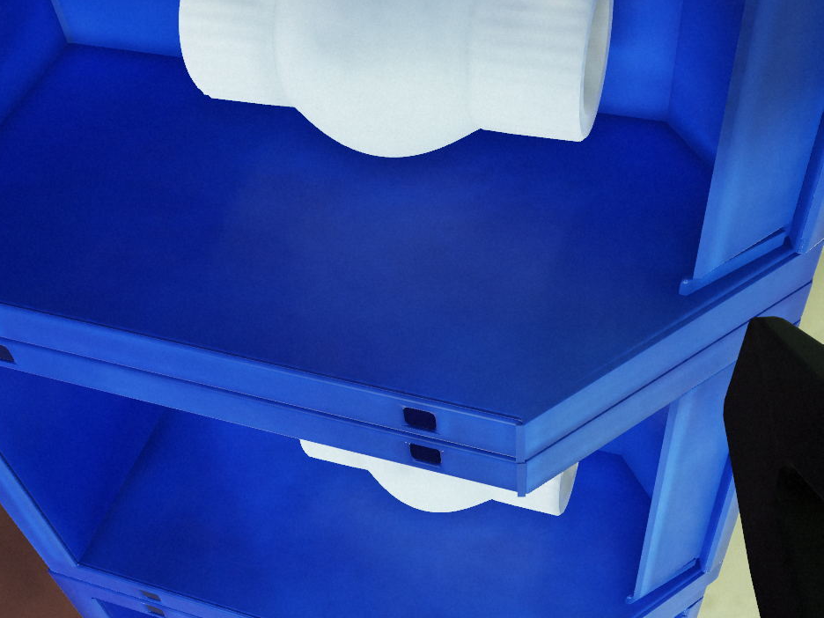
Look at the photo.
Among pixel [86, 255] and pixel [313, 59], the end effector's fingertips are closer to pixel [313, 59].
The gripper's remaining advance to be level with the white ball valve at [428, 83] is 69 millimeters.
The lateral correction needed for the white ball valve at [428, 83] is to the right.
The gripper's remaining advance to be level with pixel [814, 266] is 67 millimeters.
